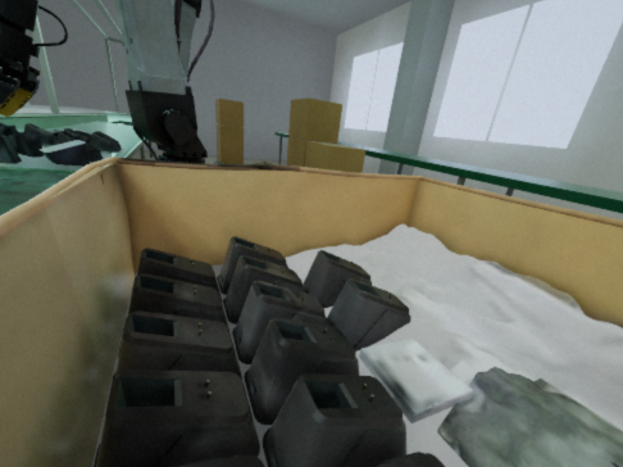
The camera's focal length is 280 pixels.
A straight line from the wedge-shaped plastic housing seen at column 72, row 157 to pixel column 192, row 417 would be 66.4cm long.
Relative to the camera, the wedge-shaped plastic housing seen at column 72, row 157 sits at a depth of 58.0cm.
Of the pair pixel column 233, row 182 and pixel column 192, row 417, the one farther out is pixel column 233, row 182.
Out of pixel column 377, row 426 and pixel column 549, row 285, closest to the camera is pixel column 377, row 426.
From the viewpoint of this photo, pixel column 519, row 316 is 23.0cm away.
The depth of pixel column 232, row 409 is 12.0cm.
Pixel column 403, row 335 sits 20.1cm from the camera.
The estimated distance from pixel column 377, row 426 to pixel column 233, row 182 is 24.0cm.
